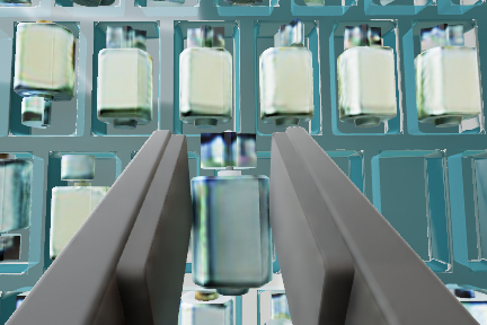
(1) distance gripper fingertips→the cream rectangular block at pixel (207, 105) (metres)? A rough figure will do.
Solution: 0.05
